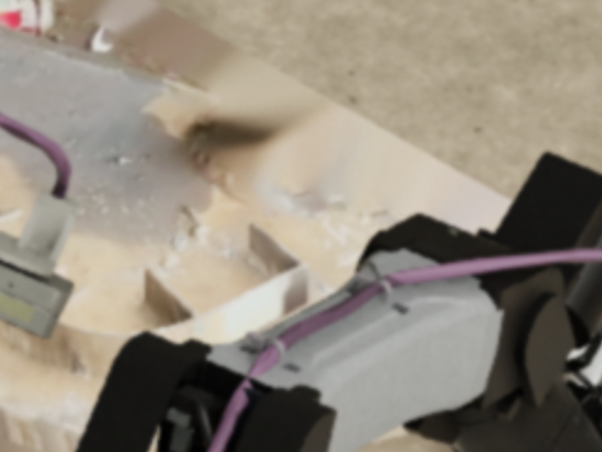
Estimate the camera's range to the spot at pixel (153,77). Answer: approx. 377 cm
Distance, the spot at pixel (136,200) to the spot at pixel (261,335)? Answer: approx. 65 cm
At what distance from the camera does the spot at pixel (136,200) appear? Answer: approx. 370 cm
